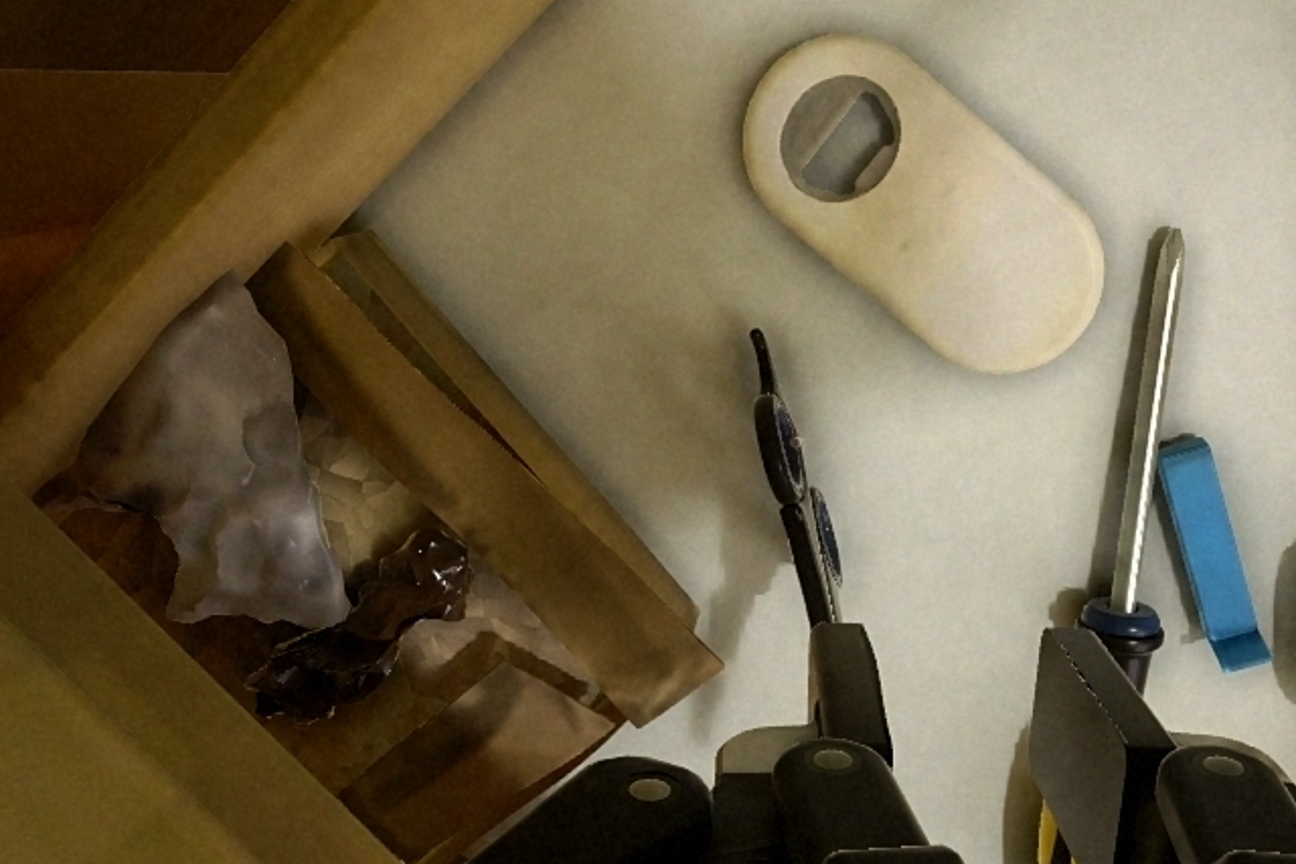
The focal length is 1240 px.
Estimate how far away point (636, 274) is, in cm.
33.4
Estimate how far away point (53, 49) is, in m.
1.043
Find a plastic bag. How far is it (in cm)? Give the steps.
Location: (140, 454)
Edges: (125, 379), (340, 562)
Size in pixels = sqrt((340 - 125)^2 + (562 - 379)^2) = 282 px
Real size ≈ 6.9 cm
Distance from the camera = focal length * real size / size in pixels = 1240 * 6.9 / 282 = 30.3 cm
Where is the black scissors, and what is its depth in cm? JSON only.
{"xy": [796, 504], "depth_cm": 31.0}
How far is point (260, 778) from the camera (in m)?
0.184
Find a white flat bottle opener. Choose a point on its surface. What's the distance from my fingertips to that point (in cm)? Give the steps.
Where the fingertips would meet: pixel (944, 688), depth ≈ 17.1 cm
White flat bottle opener: pixel (997, 286), depth ≈ 31.5 cm
Forward = object depth - fingertip depth = 31.5 - 17.1 = 14.4 cm
Right of the fingertips ≈ 3.7 cm
Down from the fingertips ≈ -8.2 cm
Straight-line distance = sqrt(forward^2 + right^2 + down^2) = sqrt(14.4^2 + 3.7^2 + (-8.2)^2) = 17.0 cm
